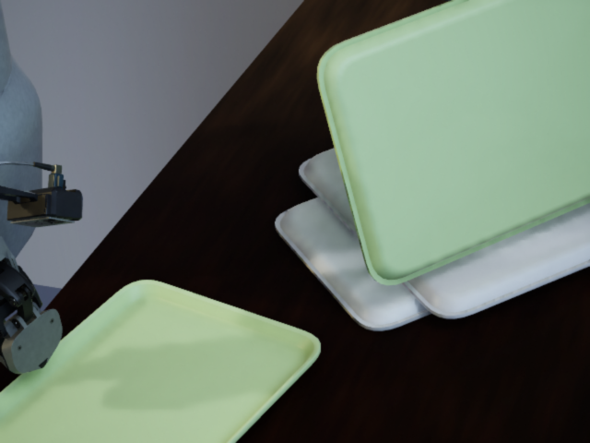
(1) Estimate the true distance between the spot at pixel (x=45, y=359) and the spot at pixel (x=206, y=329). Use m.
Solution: 0.15
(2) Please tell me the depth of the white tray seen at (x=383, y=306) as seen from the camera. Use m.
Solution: 1.44
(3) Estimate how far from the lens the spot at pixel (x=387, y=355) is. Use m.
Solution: 1.41
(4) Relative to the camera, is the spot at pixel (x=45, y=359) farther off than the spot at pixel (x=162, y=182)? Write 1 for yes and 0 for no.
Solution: 0
